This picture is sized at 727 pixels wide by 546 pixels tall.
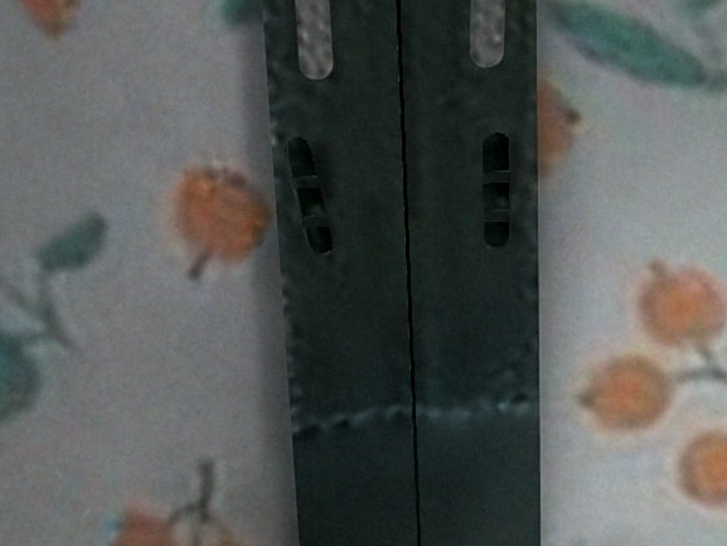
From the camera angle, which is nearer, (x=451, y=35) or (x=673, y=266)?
(x=451, y=35)

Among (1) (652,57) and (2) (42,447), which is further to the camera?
(2) (42,447)

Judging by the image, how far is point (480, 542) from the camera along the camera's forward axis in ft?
0.749

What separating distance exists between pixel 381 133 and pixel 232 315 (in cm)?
6.5

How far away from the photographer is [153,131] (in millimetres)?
230

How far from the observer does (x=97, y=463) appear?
0.249m

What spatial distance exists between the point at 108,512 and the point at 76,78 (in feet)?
0.386

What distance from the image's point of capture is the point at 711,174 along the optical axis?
0.221 m

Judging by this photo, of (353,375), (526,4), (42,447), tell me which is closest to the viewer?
(526,4)

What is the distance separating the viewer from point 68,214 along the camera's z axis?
236 millimetres

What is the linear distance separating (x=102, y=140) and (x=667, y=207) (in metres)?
0.143

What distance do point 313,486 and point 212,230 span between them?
7.0cm

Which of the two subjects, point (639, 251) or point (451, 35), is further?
point (639, 251)

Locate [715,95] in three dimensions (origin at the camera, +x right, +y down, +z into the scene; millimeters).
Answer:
(85, -43, 217)

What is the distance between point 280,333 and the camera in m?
0.238

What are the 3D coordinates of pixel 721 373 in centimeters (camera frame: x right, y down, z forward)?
(9.2, 2.6, 23.0)

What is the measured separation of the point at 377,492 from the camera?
228mm

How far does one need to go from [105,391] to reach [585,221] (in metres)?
0.135

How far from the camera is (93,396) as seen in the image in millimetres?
246

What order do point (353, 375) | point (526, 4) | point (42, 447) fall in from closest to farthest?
point (526, 4) < point (353, 375) < point (42, 447)

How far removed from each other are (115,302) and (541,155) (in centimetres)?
11.7

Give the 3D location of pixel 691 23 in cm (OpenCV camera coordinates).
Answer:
(7.8, -5.9, 21.4)

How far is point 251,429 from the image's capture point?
244mm
